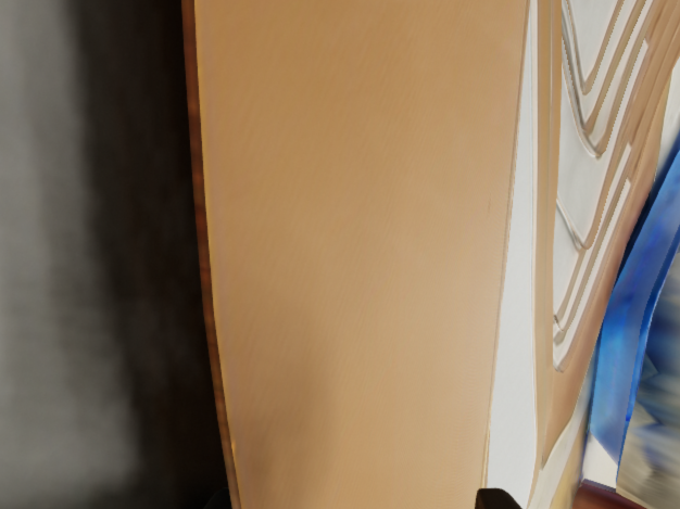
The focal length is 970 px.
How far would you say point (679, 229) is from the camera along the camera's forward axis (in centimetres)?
62.3

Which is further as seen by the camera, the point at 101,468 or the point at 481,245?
the point at 481,245

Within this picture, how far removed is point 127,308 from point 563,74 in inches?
11.80

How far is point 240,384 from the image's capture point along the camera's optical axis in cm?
8.2

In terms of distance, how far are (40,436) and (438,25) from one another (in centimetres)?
7.5

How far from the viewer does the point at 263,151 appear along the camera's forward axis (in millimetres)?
78

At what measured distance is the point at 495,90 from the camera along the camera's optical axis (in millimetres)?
173

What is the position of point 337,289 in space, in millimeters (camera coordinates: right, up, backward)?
(0, -4, -104)

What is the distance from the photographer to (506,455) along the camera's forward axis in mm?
302

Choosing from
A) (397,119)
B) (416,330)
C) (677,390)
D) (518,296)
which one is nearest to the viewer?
(397,119)

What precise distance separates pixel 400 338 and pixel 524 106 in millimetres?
114

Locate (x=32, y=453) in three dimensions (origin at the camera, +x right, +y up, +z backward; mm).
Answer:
(-24, -16, -76)

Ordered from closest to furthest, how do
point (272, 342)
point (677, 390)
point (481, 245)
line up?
point (272, 342), point (481, 245), point (677, 390)

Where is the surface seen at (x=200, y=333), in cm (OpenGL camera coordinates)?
(-1.4, -0.8, -9.5)

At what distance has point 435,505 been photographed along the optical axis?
0.190m

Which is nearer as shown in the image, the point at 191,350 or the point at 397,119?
the point at 191,350

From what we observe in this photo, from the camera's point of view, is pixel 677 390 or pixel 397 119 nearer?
pixel 397 119

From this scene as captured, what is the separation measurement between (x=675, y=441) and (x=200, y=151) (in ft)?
1.923

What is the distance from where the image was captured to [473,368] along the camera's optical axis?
0.204 m

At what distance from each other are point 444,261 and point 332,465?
2.02 inches

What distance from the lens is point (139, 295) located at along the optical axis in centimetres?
8.4

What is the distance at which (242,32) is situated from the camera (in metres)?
0.070

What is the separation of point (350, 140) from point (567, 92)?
28.7 centimetres
